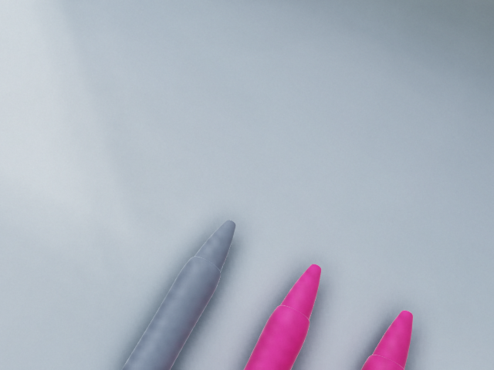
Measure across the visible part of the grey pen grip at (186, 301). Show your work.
Real size ≈ 1.2 cm
Edge pixels: (169, 290), (203, 311)
Size in pixels = √((203 − 169)² + (311 − 290)²) = 40 px
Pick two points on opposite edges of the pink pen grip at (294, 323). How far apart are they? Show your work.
Real size ≈ 1.1 cm
Edge pixels: (272, 313), (307, 330)
Size in pixels = √((307 − 272)² + (330 − 313)²) = 39 px
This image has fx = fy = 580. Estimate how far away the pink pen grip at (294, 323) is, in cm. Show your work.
Distance = focal length × real size / size in pixels = 580 × 1.1 / 39 = 16.4 cm
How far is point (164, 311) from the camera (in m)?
0.162
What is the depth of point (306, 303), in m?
0.165
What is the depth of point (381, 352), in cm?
16.0
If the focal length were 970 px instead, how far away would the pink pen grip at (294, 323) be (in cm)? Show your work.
Distance = focal length × real size / size in pixels = 970 × 1.1 / 39 = 27.4 cm
